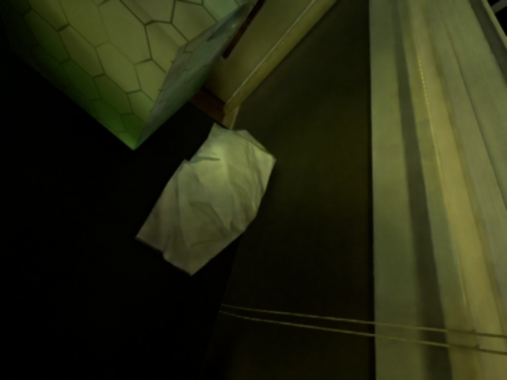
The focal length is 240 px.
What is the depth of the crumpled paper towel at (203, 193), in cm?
28.5
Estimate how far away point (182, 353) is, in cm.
22.2
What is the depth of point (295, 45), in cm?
87.8
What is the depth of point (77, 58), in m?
0.16
